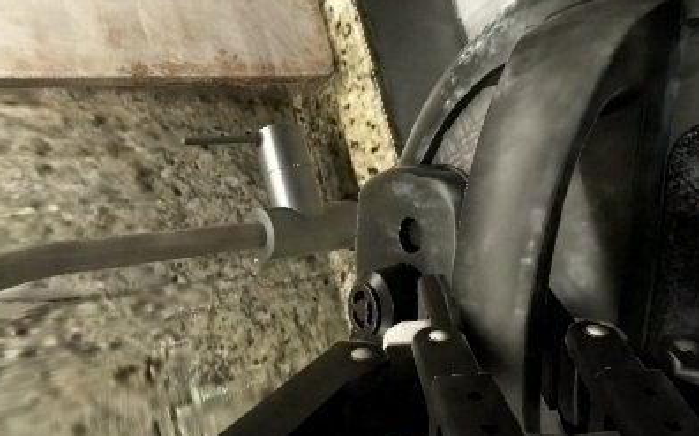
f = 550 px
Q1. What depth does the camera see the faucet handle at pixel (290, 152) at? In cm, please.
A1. 48.4

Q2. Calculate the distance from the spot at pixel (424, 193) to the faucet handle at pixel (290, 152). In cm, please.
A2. 28.8

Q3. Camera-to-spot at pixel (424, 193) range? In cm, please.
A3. 21.0

